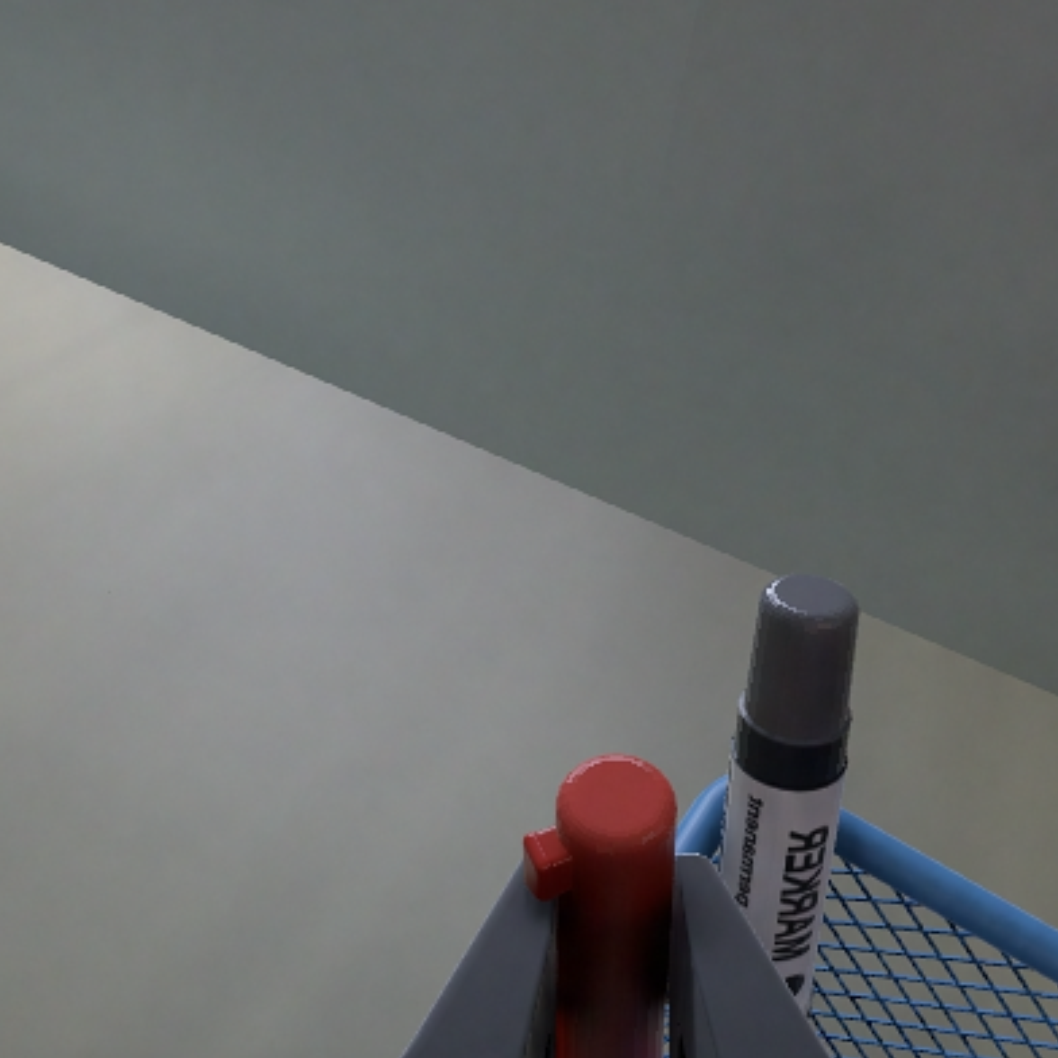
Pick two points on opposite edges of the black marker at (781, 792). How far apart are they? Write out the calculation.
Physical size ≈ 1.6 cm
Edge pixels: (726, 785), (841, 801)
Size in the image = √((841 - 726)² + (801 - 785)²) = 116 px
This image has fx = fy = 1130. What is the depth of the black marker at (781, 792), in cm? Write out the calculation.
Depth = focal length · physical size / size in the image = 1130 · 1.6 / 116 = 15.6 cm
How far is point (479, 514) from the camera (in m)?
0.36
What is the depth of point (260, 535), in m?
0.33
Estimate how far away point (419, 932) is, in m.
0.25
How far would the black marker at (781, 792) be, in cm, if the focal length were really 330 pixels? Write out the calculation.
Depth = focal length · physical size / size in the image = 330 · 1.6 / 116 = 4.6 cm
